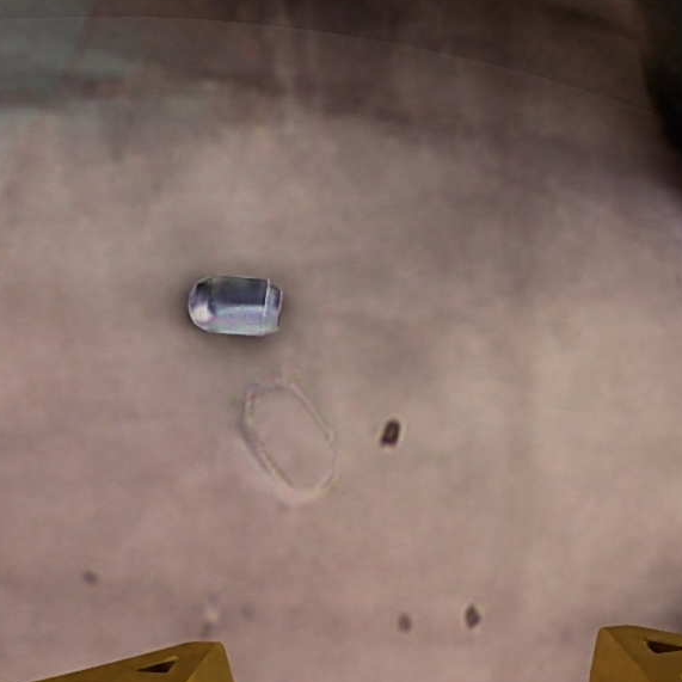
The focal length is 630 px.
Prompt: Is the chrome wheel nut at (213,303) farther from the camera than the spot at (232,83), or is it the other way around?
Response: the spot at (232,83)

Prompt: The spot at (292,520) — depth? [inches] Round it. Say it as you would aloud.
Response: eight inches

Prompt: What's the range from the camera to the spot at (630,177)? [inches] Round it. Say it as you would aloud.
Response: ten inches

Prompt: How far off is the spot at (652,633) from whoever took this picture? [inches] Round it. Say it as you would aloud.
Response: three inches

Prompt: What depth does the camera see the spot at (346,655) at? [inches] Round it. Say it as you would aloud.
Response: seven inches

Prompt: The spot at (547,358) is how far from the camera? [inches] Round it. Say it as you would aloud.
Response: nine inches

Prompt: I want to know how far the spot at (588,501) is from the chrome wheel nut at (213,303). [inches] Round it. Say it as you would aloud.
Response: six inches

